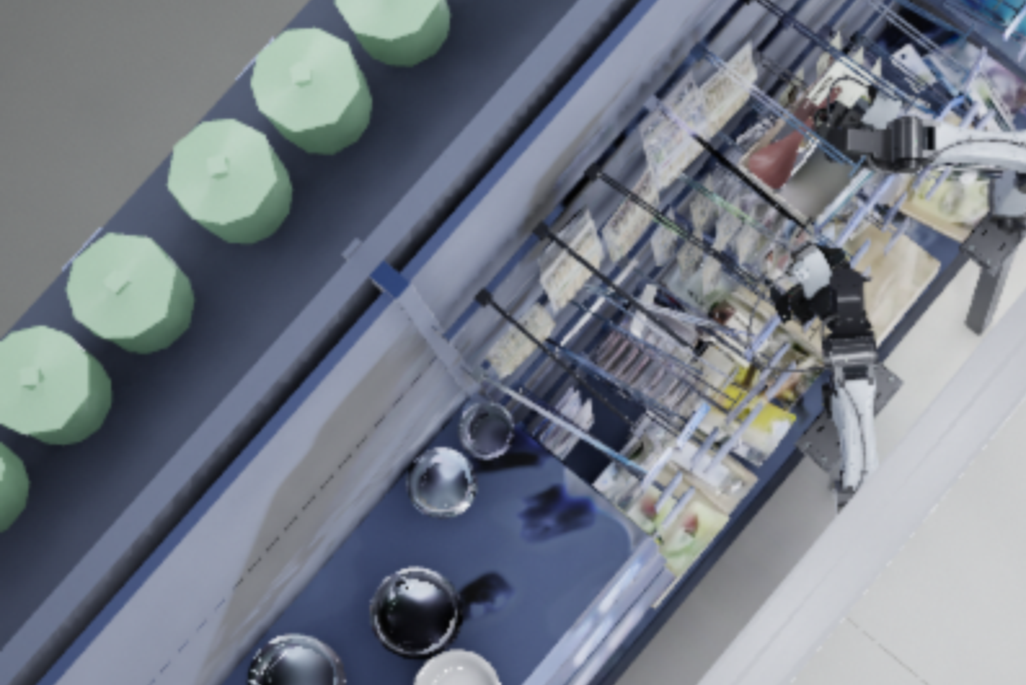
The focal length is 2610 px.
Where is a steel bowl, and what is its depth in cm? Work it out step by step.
Position in the image: (440, 492)
Edge pixels: (410, 467), (472, 498)
Size in the image = √((472 − 410)² + (498 − 467)²) = 69 px
Physical size ≈ 12.3 cm
Distance from the camera = focal length × physical size / size in the image = 2610 × 12.3 / 69 = 465.3 cm
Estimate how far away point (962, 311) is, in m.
5.614
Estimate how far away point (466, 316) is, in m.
4.091
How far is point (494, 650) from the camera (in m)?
4.561
